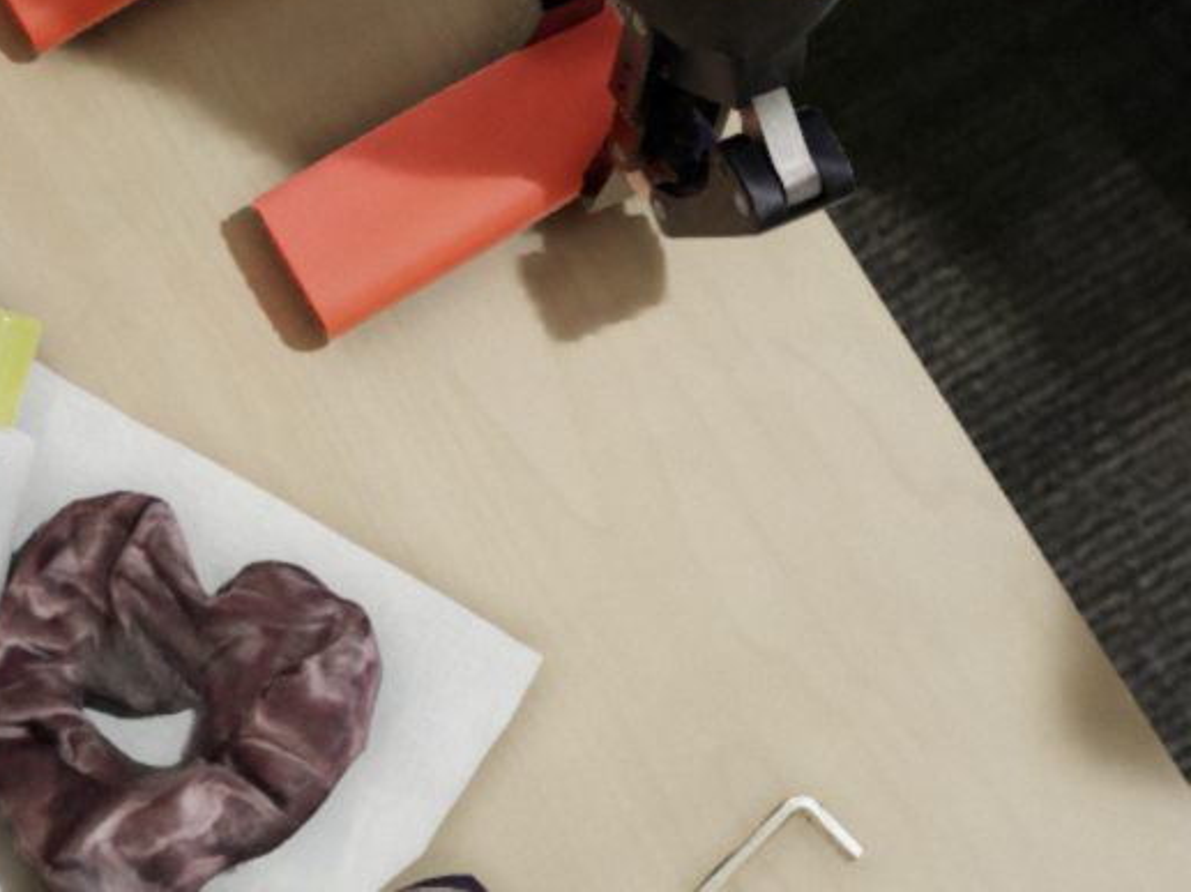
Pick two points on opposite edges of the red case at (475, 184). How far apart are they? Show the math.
Real span ≈ 4.0 cm
Endpoints: (427, 99), (507, 239)
Apparent span = sqrt((507 - 427)^2 + (239 - 99)^2) = 161 px
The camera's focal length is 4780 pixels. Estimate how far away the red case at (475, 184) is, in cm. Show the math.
Depth = focal length * real span / apparent span = 4780 * 4.0 / 161 = 118.8 cm
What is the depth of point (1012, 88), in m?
2.012
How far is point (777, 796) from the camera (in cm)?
117.1
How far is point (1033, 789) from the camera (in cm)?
117.0
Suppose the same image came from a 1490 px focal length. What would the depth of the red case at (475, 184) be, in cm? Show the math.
Depth = focal length * real span / apparent span = 1490 * 4.0 / 161 = 37.0 cm
